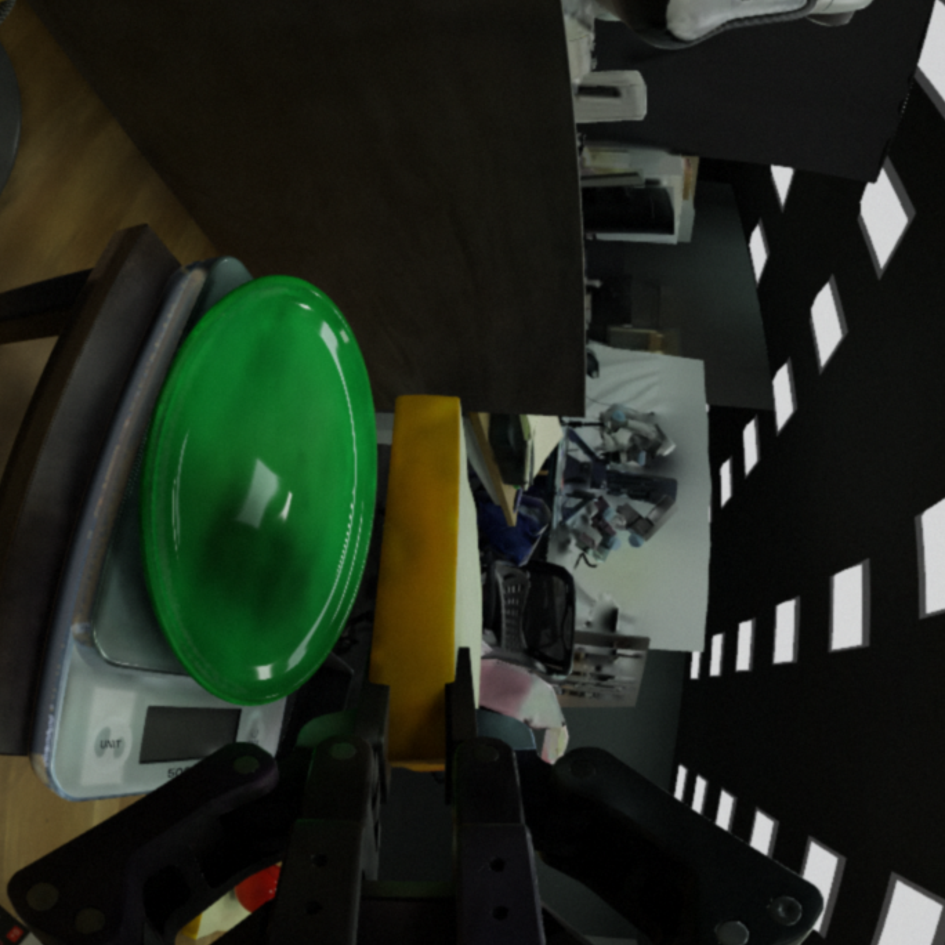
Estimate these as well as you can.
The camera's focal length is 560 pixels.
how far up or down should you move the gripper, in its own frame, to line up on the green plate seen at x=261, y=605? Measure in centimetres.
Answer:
Down by 1.5 centimeters.
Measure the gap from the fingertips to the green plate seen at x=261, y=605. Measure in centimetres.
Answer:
About 9.4 centimeters.
